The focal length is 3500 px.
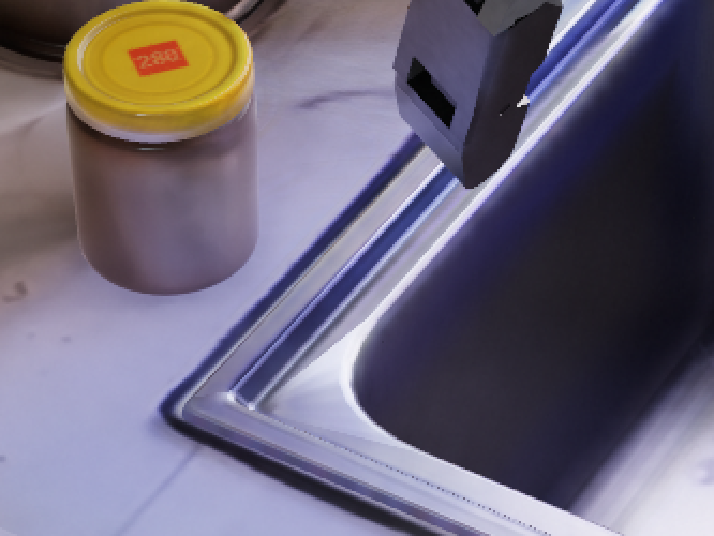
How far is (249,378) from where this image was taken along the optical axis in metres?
1.216

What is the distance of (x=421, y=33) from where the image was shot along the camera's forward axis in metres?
1.056

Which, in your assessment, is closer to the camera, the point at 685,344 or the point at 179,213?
the point at 179,213

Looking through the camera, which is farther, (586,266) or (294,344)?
(586,266)

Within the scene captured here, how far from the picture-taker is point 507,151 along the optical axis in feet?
3.693

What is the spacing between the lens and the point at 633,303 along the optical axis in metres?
1.465

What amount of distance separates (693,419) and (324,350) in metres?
0.316

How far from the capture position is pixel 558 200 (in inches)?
53.46

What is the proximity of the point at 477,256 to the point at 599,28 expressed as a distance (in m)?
0.122

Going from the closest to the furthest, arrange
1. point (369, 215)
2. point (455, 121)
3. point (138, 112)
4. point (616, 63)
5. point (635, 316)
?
1. point (455, 121)
2. point (138, 112)
3. point (369, 215)
4. point (616, 63)
5. point (635, 316)

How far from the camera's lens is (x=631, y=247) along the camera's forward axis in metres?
1.442

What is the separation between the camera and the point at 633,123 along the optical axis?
140.0 cm

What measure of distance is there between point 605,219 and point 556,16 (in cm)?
37.6

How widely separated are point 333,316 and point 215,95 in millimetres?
98

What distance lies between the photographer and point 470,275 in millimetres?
1307

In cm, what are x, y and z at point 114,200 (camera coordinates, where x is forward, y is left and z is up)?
(122.4, 8.5, 2.4)

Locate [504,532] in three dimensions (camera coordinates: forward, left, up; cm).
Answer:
(115.7, -4.9, -8.7)
